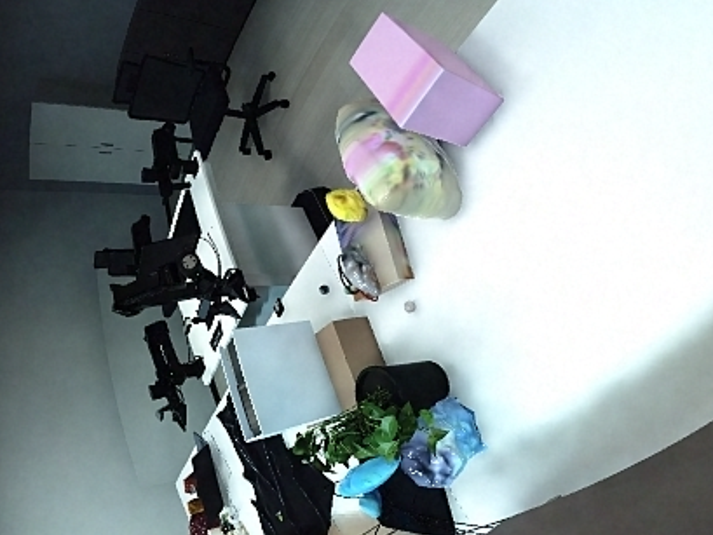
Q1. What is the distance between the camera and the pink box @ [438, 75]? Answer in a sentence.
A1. The pink box @ [438, 75] appears at a camera distance of 0.493 meters.

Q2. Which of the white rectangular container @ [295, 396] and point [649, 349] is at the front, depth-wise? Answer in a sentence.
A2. Between the white rectangular container @ [295, 396] and point [649, 349], the one that comes first in depth is point [649, 349].

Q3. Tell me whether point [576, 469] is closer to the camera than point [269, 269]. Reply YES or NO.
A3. YES.

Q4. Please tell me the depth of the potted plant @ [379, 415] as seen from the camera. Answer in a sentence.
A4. The potted plant @ [379, 415] is at a depth of 0.580 meters.

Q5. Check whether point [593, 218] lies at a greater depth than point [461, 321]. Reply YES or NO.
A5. NO.

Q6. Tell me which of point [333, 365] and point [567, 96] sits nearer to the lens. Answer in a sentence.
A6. Depth-wise, of point [333, 365] and point [567, 96], the nearer is point [567, 96].

